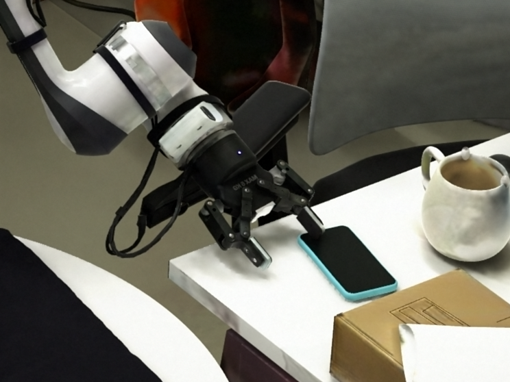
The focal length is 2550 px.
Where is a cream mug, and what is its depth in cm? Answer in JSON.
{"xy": [465, 187], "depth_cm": 310.1}
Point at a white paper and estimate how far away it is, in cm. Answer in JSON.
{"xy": [436, 354], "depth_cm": 269.3}
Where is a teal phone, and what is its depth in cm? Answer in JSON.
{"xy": [362, 273], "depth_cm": 298.9}
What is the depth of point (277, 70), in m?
4.676
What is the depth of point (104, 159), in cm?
462.8
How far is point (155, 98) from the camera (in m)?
2.949
